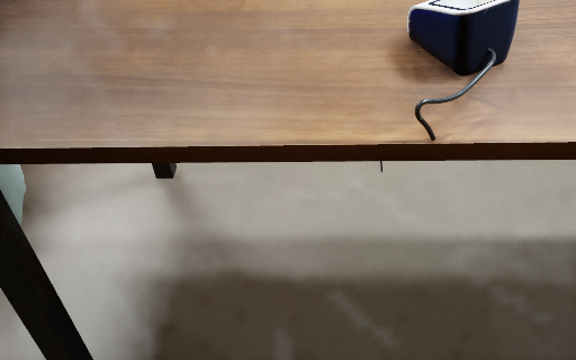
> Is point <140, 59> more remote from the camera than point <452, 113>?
yes
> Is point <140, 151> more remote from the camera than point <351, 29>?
no
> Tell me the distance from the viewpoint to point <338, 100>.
It's about 773 millimetres away.
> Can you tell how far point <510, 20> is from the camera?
Maybe 748 millimetres.
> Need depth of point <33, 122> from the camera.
Approximately 799 millimetres.
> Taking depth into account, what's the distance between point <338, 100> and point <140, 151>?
Best guess: 235 millimetres.
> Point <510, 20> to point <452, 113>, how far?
Best guess: 126 millimetres.
